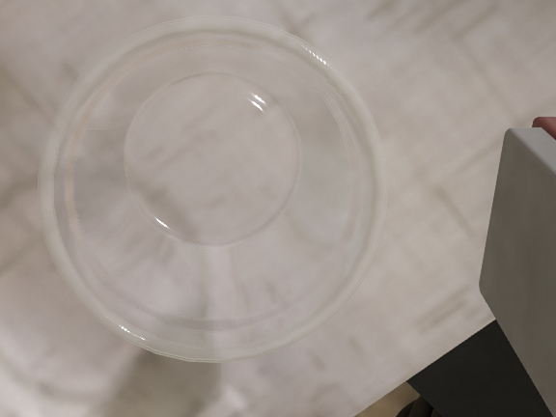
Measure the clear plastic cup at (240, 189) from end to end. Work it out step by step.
Actual size: about 4.4 cm
Endpoints: (37, 189), (389, 189)
Apparent size = 389 - 37 = 352 px
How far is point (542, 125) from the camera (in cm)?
7.0
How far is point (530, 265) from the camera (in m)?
0.065
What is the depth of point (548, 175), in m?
0.062
